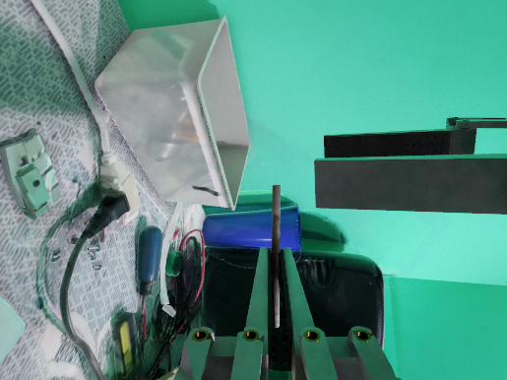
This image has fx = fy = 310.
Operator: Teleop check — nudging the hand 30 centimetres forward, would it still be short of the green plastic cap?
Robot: No.
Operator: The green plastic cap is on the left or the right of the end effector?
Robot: Left.
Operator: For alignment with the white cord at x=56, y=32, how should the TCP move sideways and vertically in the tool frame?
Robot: Left 14.0 centimetres / up 14.3 centimetres.
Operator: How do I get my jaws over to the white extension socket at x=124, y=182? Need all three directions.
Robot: Left 12.2 centimetres / up 3.7 centimetres / forward 7.0 centimetres.
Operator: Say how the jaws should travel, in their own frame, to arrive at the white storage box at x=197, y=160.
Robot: Left 7.0 centimetres / up 4.8 centimetres / forward 10.9 centimetres.
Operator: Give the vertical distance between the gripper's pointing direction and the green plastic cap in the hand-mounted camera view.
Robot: Down 10.2 centimetres.
